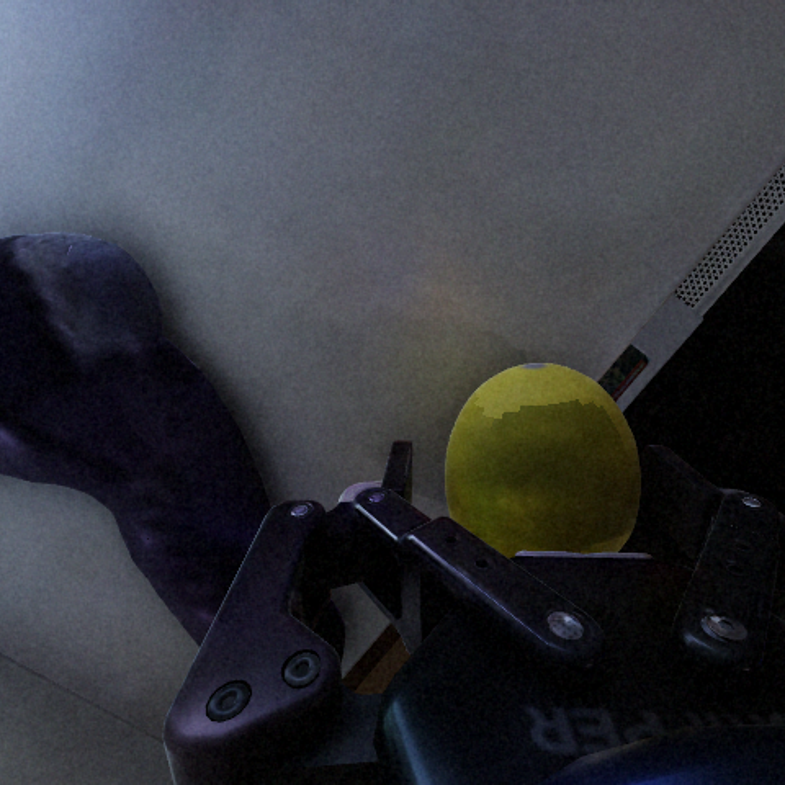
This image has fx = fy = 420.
> how much the gripper must go left-right, up-down and front-back for touching point (509,254)?
(a) 6 mm to the left, 75 mm up and 16 mm forward (b) 6 mm to the left, 75 mm down and 16 mm forward
a
> how much the gripper must go left-right, up-down and front-back for touching point (273,229)?
(a) 96 mm to the left, 84 mm down and 18 mm forward (b) 96 mm to the right, 84 mm down and 18 mm forward (c) 96 mm to the left, 84 mm up and 18 mm forward (d) 96 mm to the right, 84 mm up and 18 mm forward
c
> how much the gripper must go left-right, up-down and front-back for touching point (136,651)?
(a) 189 mm to the right, 121 mm up and 10 mm forward (b) 189 mm to the left, 121 mm up and 10 mm forward (c) 189 mm to the right, 121 mm down and 10 mm forward (d) 189 mm to the left, 121 mm down and 10 mm forward
d
